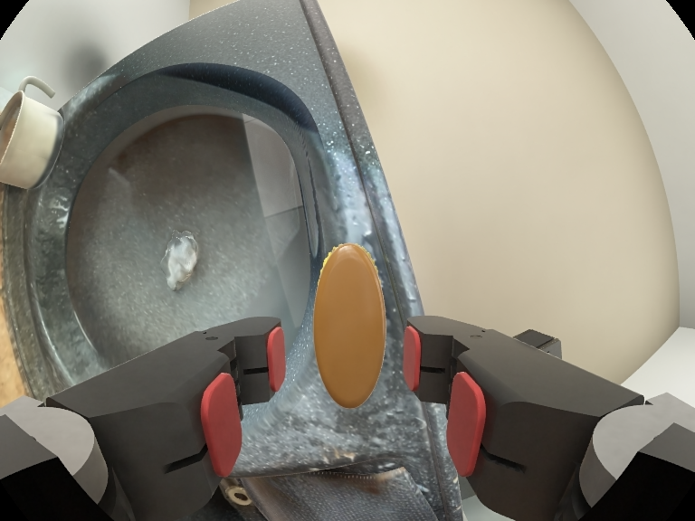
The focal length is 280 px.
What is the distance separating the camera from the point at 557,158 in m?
1.134

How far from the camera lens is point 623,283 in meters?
1.126

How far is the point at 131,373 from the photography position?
65mm

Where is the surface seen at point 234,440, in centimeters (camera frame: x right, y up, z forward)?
(-4.0, -6.4, 8.1)

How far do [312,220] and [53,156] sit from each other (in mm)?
425

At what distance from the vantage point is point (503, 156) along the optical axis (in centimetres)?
113.4

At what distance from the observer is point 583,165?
3.720 ft

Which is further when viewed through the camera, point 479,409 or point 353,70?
point 353,70

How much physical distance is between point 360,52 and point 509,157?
88.8 centimetres

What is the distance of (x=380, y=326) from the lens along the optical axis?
20.8 centimetres

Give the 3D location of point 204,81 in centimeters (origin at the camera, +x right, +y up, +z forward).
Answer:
(-17.6, 21.9, 26.9)

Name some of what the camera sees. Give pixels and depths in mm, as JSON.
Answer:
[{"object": "cream container", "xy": [49, 150], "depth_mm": 227}, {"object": "scrub brush", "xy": [344, 345], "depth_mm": 208}]

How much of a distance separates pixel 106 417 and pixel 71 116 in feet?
1.676

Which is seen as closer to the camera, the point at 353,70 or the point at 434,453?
the point at 434,453

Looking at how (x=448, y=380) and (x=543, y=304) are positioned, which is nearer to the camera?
(x=448, y=380)

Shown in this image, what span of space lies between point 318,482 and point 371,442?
0.115 meters

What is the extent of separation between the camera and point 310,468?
24.6 centimetres

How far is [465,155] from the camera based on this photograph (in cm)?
113.4
